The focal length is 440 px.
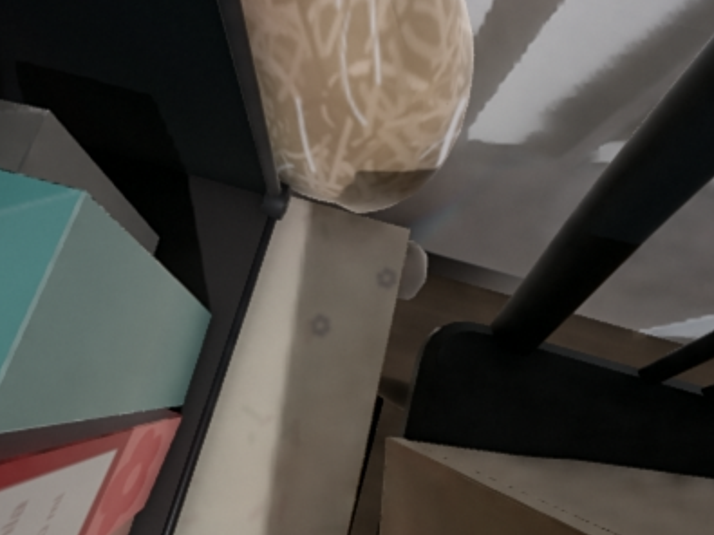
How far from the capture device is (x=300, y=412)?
298 millimetres

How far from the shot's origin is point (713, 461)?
329 mm

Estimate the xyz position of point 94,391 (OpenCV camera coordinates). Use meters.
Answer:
(-0.086, 0.040, 0.138)

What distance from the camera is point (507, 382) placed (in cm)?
32.0

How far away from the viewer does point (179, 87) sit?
21.3 cm

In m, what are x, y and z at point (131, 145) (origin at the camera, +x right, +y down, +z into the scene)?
(-0.157, -0.084, 0.287)

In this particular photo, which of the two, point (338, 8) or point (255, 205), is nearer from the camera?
point (338, 8)

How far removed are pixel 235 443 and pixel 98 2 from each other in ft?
0.834

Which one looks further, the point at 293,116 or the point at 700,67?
the point at 293,116

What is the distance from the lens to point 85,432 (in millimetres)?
144

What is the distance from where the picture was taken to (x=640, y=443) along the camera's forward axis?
32.4 centimetres

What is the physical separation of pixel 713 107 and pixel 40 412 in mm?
226

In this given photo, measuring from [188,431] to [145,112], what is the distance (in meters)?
0.192

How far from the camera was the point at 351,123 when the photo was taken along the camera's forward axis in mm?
223

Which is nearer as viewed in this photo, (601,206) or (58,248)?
(58,248)

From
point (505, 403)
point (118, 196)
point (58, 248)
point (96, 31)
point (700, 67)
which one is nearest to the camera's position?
point (58, 248)

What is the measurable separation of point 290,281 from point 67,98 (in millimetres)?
182

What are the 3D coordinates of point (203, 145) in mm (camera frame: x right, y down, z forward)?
(-98, -77, 265)

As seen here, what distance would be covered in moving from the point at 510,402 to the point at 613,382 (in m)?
0.076

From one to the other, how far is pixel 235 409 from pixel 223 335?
0.166 feet

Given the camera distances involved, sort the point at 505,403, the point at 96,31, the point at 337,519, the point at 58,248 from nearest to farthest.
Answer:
the point at 58,248 → the point at 96,31 → the point at 337,519 → the point at 505,403

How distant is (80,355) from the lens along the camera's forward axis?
122 mm

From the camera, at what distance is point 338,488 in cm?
29.1
